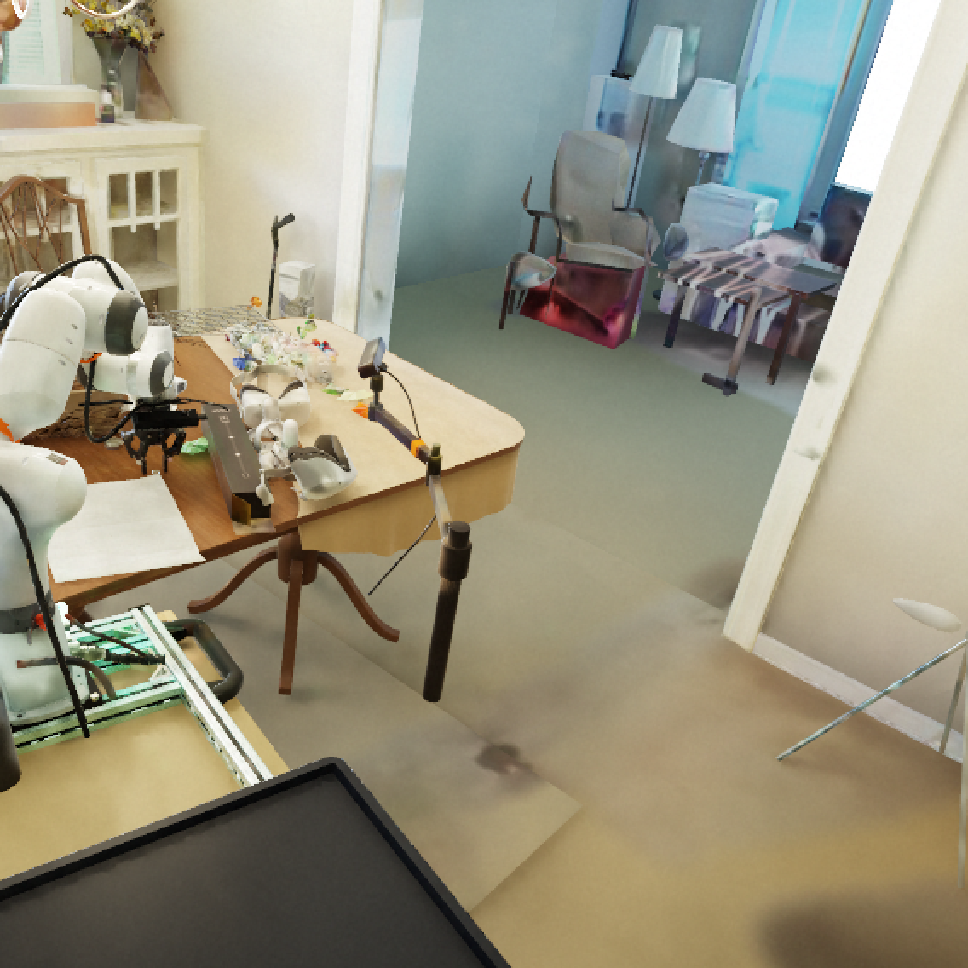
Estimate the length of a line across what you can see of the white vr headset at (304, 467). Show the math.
Physical size ≈ 11.1 cm
Edges: (301, 448), (309, 499)
Size in pixels = √((309 - 301)² + (499 - 448)²) = 52 px
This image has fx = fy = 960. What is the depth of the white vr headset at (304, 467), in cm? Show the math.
Depth = focal length × physical size / size in pixels = 960 × 11.1 / 52 = 204.9 cm
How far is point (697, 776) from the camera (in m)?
2.703
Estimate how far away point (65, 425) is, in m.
2.232
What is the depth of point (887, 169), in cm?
249.1
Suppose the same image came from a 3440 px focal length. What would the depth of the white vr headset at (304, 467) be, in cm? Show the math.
Depth = focal length × physical size / size in pixels = 3440 × 11.1 / 52 = 734.3 cm
